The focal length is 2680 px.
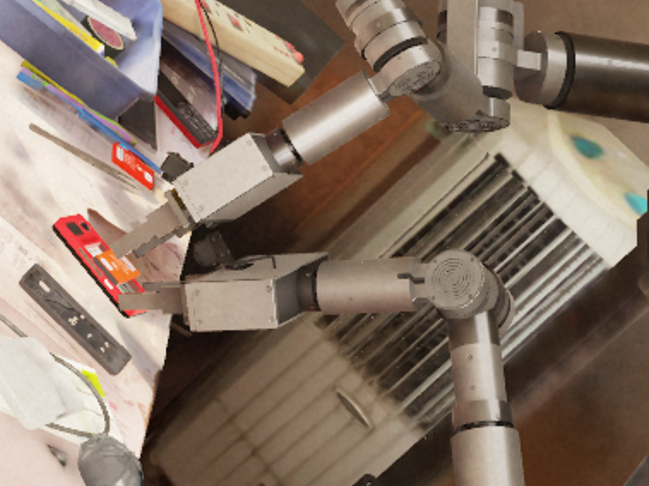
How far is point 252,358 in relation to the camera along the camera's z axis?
12.571ft

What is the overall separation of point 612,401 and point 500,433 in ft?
0.795

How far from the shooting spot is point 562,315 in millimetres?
2633

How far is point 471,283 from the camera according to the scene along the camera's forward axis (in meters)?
2.341

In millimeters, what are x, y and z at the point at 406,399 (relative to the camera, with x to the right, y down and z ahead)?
(118, 224, 3843)

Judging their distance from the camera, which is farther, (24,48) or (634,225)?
(634,225)

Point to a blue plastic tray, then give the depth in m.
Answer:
(100,88), 2.696 m

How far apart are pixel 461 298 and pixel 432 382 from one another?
4.866ft

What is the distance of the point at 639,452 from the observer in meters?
2.551

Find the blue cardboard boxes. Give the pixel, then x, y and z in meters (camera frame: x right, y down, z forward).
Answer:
[197,79], at (-0.140, -0.180, 2.958)

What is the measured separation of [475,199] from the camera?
374.8 cm

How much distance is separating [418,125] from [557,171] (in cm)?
28.5

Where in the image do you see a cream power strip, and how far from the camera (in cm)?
(256, 52), 304.0 cm

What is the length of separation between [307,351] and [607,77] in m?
1.156

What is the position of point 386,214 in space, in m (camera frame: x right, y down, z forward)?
(0.085, -0.039, 3.727)

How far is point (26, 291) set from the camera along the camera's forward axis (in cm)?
234.1

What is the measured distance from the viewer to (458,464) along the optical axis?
2.327 m

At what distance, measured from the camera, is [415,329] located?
383.5 cm

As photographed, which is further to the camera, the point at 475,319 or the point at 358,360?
the point at 358,360

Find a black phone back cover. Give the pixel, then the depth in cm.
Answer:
(31,284), 235.7 cm

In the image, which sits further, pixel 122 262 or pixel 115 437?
pixel 122 262
